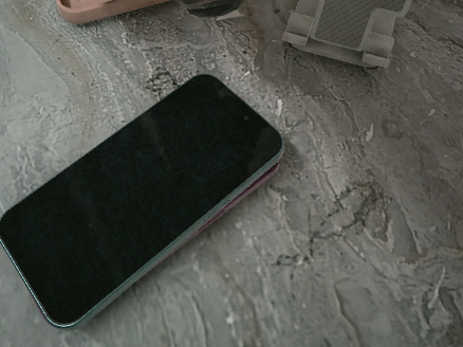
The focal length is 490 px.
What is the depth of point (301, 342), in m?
0.23
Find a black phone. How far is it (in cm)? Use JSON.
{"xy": [158, 196], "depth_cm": 24.7}
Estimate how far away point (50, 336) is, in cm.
23.2
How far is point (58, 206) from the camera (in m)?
0.25
